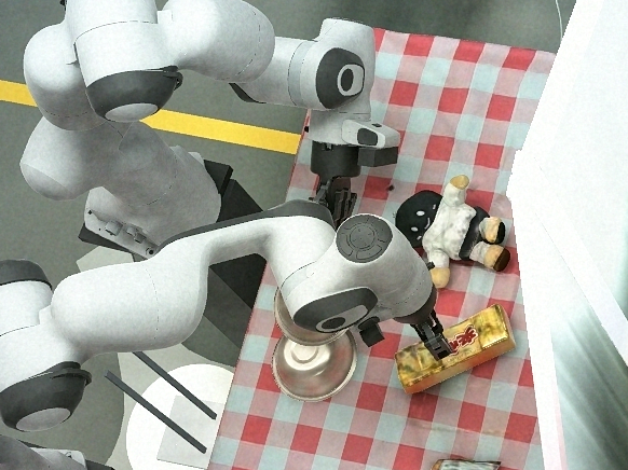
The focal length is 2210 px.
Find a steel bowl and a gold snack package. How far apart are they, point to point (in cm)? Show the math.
Steel bowl: at (296, 376), depth ≈ 321.0 cm
Gold snack package: at (491, 329), depth ≈ 314.5 cm
Offset across the image ≈ 29.0 cm
Depth offset = 321.0 − 314.5 = 6.5 cm
Total distance = √(offset across the image² + depth offset²) = √(29.0² + 6.5²) = 29.7 cm
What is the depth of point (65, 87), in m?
2.828
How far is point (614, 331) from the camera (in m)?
2.504
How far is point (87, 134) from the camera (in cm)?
305.7
